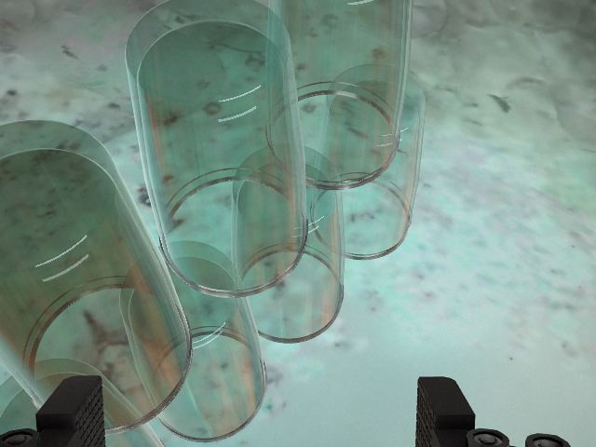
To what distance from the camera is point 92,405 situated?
0.459 ft

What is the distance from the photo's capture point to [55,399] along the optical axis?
135mm

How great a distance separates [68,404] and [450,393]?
77mm

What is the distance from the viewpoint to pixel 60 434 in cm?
12.8

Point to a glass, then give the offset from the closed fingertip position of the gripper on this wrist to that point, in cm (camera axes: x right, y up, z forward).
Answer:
[185, 87], offset (-2.5, 8.2, 5.2)

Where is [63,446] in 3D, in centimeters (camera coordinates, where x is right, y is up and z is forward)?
(-4.3, -4.1, 12.3)

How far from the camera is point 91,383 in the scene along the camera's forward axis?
143 millimetres

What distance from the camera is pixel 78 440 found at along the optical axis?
0.131 meters

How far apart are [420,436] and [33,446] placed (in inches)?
3.03

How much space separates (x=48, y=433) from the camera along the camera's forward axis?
0.128 m

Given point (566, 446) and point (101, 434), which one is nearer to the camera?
point (566, 446)

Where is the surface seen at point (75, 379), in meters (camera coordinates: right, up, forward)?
(-0.048, -0.033, 0.145)

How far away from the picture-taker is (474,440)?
120 mm

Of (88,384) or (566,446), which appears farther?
(88,384)

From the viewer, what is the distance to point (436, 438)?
0.418 ft
